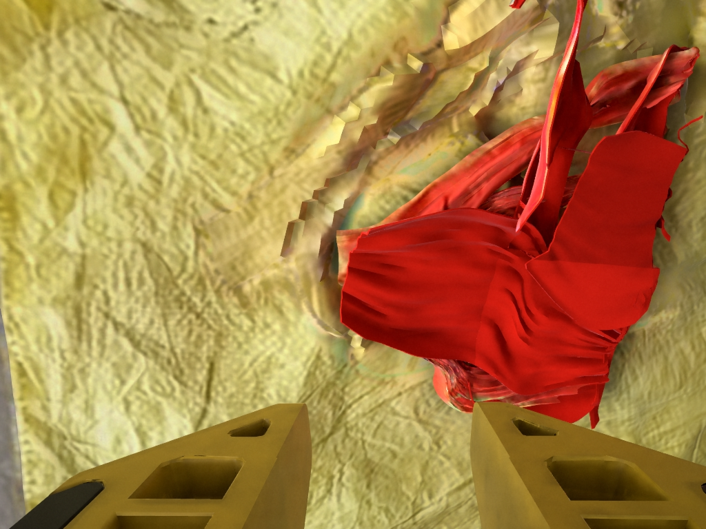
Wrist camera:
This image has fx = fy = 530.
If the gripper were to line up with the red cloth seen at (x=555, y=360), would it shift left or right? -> Right.
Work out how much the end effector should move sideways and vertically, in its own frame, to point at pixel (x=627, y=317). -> Right 9.6 cm / down 4.7 cm.
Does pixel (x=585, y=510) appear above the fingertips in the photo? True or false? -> False.
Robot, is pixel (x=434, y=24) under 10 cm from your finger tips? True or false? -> False.
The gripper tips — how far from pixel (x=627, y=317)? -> 15.1 cm.
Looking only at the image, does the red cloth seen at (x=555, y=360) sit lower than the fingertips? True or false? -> False.
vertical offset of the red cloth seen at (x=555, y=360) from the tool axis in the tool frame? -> Down 7.4 cm.
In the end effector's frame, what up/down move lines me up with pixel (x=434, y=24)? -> Up 5.5 cm.
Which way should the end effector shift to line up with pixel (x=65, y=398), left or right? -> Left.
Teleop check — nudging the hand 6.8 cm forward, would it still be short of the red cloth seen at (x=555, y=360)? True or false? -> True.
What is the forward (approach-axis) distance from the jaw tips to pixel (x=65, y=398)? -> 7.8 cm.
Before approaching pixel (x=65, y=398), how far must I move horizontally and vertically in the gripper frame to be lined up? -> Left 11.8 cm / down 7.0 cm.
